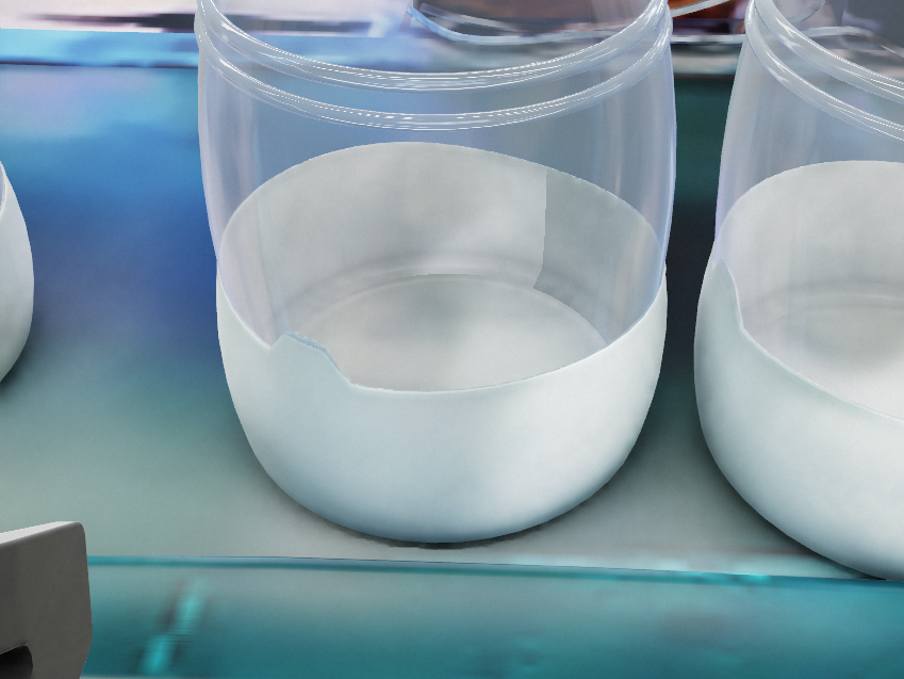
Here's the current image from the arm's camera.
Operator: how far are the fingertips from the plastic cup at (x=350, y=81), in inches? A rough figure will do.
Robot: 8
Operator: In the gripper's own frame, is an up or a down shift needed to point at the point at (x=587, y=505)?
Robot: down
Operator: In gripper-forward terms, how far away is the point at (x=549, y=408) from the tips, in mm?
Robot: 247
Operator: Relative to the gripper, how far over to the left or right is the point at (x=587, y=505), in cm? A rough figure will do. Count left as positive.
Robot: -2
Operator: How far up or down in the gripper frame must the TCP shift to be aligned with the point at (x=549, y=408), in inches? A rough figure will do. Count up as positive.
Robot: -3
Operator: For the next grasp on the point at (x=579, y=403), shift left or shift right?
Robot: right
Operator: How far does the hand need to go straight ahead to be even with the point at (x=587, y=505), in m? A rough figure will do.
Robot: 0.29
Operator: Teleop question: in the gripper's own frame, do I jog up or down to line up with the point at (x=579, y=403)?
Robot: down
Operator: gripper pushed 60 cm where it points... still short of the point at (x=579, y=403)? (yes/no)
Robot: No
